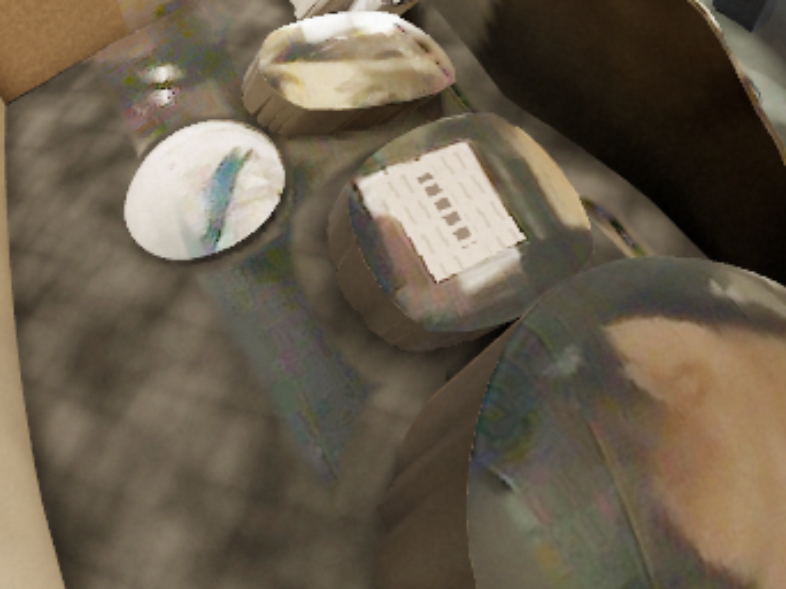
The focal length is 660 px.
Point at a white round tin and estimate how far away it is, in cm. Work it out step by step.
Position in the image: (240, 171)
Edges: (126, 227), (277, 151)
Size in pixels = √((277 - 126)² + (227 - 151)²) = 169 px
Physical size ≈ 9.5 cm
Depth = focal length × physical size / size in pixels = 660 × 9.5 / 169 = 37.1 cm
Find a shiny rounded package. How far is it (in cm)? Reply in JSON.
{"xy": [355, 58], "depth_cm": 34.1}
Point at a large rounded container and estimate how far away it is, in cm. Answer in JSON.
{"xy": [658, 539], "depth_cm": 18.4}
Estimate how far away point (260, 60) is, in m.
0.35
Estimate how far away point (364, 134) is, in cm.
37.3
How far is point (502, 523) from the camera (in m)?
0.20
